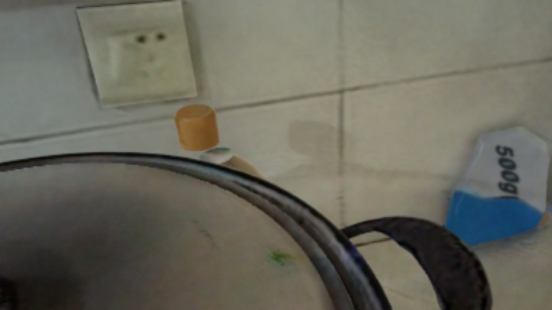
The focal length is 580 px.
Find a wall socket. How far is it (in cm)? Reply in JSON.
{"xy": [120, 47], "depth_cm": 49.7}
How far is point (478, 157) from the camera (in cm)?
65.5
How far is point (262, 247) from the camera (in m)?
0.282
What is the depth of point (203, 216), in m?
0.296
